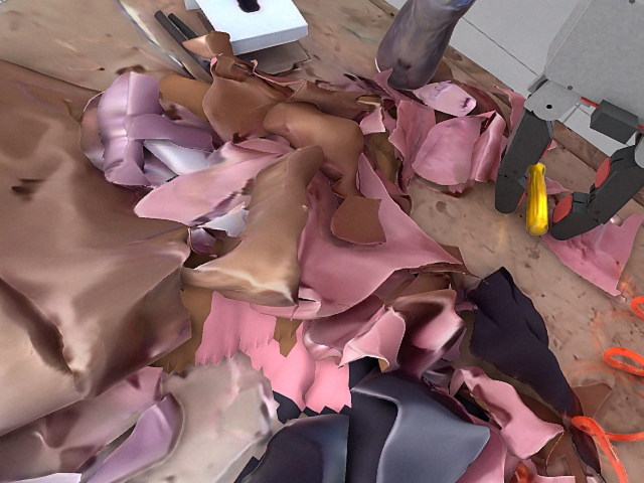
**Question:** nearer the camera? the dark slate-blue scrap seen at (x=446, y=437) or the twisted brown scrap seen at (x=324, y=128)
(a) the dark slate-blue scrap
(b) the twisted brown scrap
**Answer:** a

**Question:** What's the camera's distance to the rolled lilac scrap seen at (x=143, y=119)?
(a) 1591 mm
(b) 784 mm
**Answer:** b

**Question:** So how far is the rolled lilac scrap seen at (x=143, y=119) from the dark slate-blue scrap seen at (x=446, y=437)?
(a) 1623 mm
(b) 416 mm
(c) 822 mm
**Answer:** b

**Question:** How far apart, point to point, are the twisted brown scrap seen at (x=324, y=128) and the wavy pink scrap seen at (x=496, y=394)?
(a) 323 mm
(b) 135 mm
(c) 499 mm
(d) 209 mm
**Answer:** a

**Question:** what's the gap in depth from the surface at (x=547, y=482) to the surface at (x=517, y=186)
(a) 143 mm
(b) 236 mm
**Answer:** a

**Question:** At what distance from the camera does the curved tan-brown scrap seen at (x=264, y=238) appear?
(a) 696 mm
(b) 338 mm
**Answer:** a

